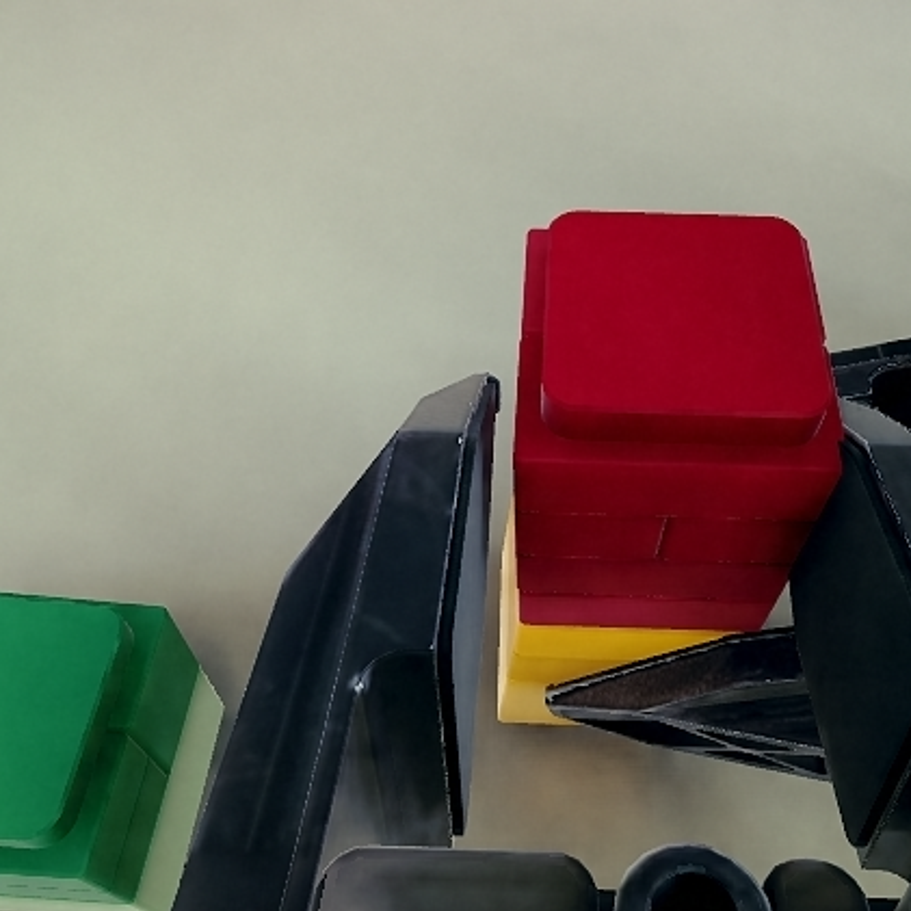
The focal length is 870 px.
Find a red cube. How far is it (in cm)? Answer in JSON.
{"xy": [702, 520], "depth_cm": 8.9}
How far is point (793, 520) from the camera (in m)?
0.089
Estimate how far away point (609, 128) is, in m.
0.239
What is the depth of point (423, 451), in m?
0.076
